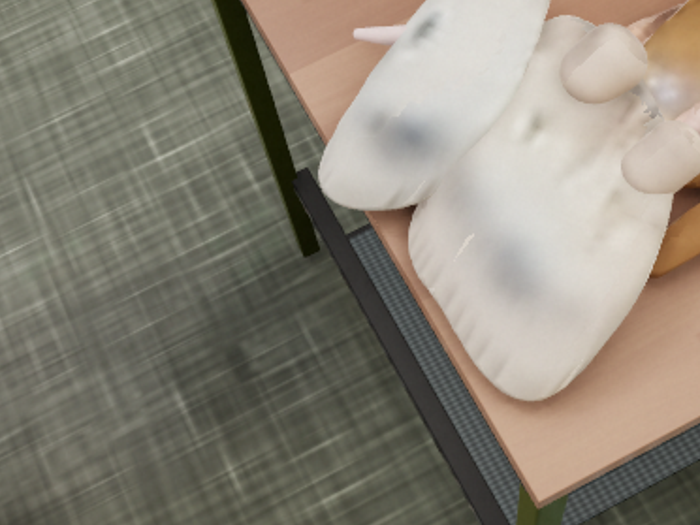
Q: Depth comparison between point (40, 236) and the white plush toy seen at (495, 181): which is farther? Answer in a sentence.
A: Depth comparison of point (40, 236) and the white plush toy seen at (495, 181): the farther is point (40, 236).
Q: Which one is deeper in the image, point (341, 196) or point (206, 320)? Answer in a sentence.
A: Depth comparison of point (206, 320) and point (341, 196): the farther is point (206, 320).
Q: Let me know the depth of point (296, 222). (Unit: centimetres) Tell me briefly.
A: In camera coordinates, point (296, 222) has a depth of 110.3 cm.
